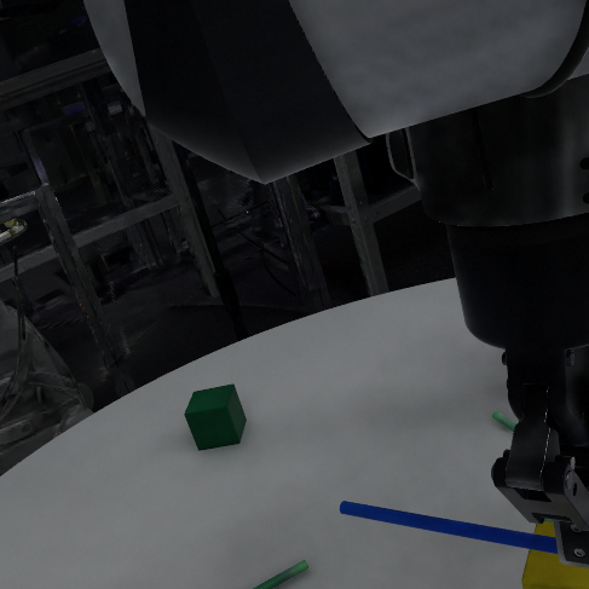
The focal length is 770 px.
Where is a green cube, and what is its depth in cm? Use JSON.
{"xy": [218, 423], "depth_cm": 82.0}
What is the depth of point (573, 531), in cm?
33.8
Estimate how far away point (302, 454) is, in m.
0.774
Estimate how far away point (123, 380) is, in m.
2.059
